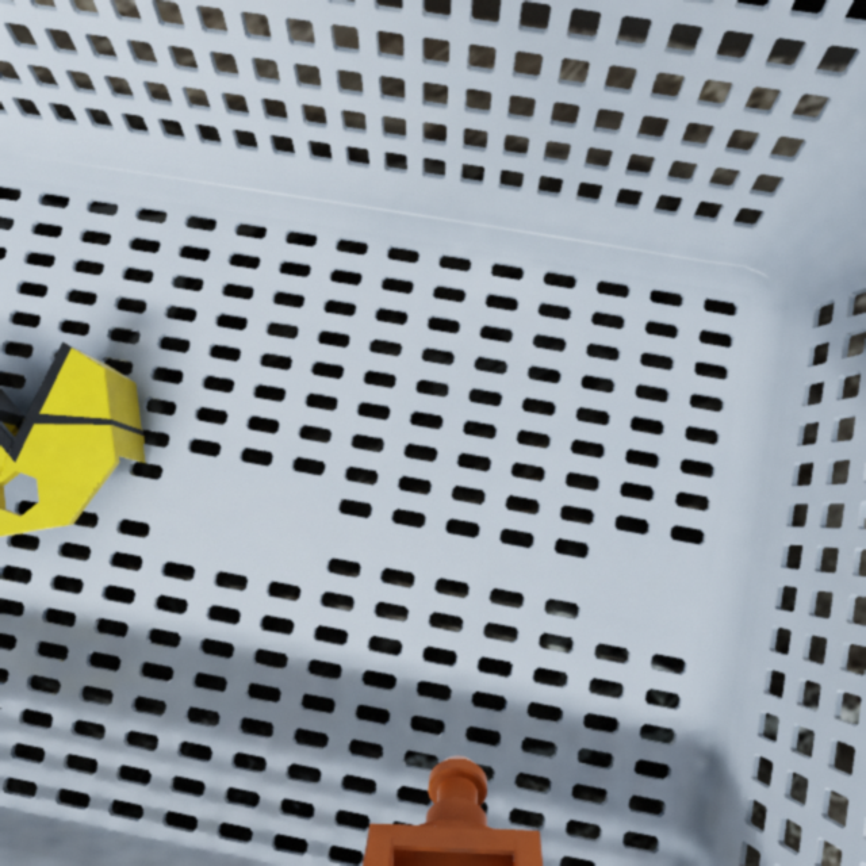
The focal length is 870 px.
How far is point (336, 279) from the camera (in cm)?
25.7
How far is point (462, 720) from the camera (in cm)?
23.2
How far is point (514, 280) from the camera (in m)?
0.247
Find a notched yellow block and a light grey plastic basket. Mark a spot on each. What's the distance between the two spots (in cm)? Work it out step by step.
Notched yellow block: pixel (54, 443), depth ≈ 22.5 cm
Light grey plastic basket: pixel (770, 292), depth ≈ 24.2 cm
Gap across the image ≈ 19.6 cm
Depth gap = 24.2 - 22.5 = 1.7 cm
Straight-line distance = √(gap across the image² + depth gap²) = √(19.6² + 1.7²) = 19.7 cm
